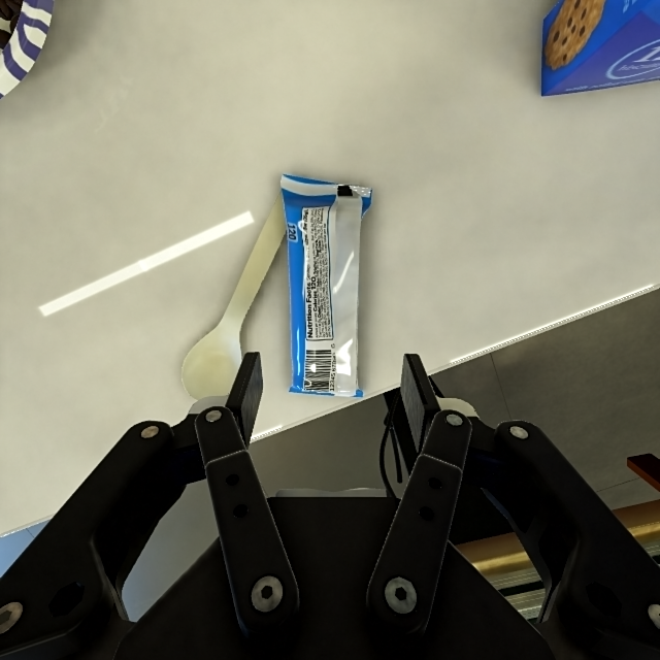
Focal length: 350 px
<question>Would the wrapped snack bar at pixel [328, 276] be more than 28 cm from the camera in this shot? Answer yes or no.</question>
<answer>No.</answer>
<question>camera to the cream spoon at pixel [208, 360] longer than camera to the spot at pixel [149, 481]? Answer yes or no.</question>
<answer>Yes.</answer>
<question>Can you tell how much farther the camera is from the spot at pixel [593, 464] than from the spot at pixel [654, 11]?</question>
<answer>114.6 cm.</answer>
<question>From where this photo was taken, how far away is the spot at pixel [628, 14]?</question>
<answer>13.2 cm.</answer>
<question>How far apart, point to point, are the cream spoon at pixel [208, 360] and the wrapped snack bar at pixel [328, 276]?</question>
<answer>10.0 cm.</answer>
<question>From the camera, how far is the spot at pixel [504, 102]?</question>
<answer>19.1 cm.</answer>
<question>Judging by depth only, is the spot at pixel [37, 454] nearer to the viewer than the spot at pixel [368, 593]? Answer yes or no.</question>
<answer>No.</answer>
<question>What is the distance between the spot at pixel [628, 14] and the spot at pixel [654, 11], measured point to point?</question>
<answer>0.8 cm.</answer>
